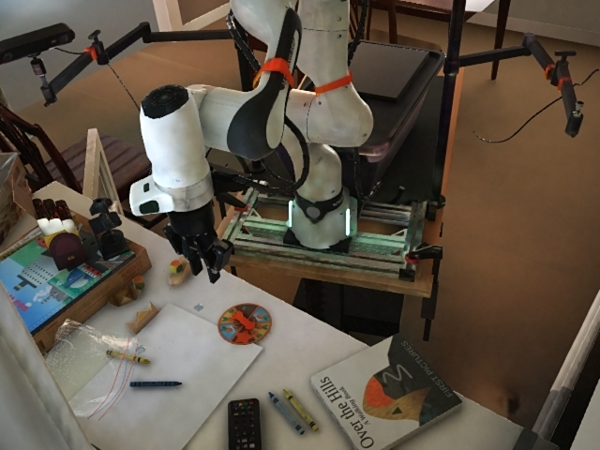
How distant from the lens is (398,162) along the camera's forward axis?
1.83 m

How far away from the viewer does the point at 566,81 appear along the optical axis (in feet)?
3.92

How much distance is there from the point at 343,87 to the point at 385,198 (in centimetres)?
52.5

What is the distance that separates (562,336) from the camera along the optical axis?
2.34m

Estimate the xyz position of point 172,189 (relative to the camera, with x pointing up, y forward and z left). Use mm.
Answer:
(53, 896, 191)

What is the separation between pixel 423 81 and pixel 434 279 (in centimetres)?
63.8

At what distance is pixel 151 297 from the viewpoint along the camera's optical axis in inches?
44.75

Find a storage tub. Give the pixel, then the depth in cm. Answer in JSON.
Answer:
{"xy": [392, 122], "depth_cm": 160.3}

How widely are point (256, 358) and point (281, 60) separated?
19.41 inches

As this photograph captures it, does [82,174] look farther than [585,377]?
Yes

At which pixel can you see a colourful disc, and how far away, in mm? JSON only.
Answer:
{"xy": [249, 329], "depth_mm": 1052}

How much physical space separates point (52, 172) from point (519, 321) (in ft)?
6.87

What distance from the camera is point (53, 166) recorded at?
8.756ft

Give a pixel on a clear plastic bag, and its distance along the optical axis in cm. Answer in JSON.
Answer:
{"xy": [89, 384], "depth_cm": 93.7}

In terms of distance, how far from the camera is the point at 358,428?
886 mm

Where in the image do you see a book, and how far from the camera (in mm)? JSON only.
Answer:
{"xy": [395, 379], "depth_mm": 949}

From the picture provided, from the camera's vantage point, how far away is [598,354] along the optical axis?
2.27 meters

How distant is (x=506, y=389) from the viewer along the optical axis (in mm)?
2174

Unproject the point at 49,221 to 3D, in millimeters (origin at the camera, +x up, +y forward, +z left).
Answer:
(6, 1066, 450)

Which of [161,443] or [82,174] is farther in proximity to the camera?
[82,174]

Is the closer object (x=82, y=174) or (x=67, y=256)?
(x=67, y=256)
